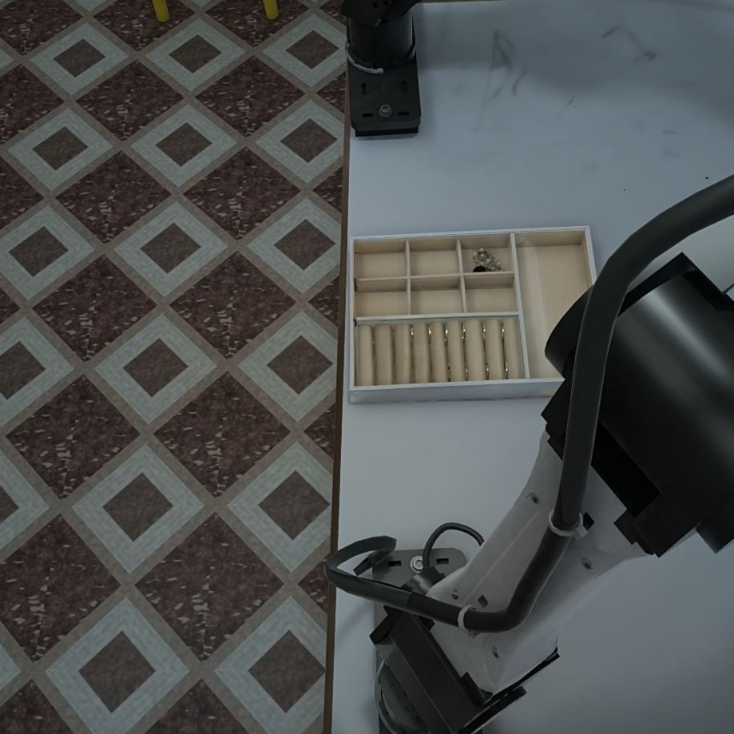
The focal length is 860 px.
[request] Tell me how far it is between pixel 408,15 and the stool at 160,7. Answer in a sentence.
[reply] It comes to 137.3 centimeters.
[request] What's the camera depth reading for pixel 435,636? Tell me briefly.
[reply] About 46.6 centimeters from the camera.
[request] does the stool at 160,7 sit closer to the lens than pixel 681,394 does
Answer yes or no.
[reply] No.
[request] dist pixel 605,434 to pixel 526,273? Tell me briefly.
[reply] Somewhere around 46.3 centimeters.
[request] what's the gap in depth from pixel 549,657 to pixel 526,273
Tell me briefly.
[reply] Something like 30.4 centimeters.
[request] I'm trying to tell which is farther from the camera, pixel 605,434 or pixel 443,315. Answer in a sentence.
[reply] Pixel 443,315 is more distant.
